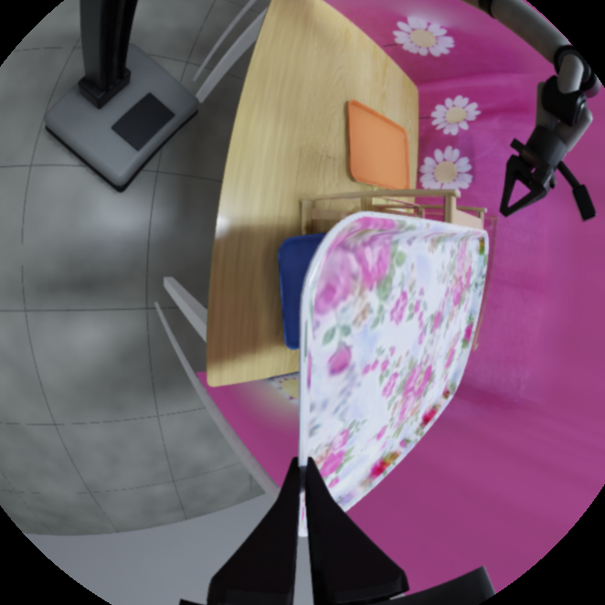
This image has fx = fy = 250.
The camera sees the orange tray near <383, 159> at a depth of 23.8 inches.
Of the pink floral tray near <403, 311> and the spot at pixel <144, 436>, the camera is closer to the pink floral tray near <403, 311>.
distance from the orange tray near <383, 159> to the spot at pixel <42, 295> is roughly 53.3 inches
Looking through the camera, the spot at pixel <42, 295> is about 25.4 inches away.
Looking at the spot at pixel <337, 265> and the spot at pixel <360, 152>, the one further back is the spot at pixel <360, 152>.
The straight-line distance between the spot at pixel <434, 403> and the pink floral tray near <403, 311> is 8.2 inches.
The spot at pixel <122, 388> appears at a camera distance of 37.8 inches.
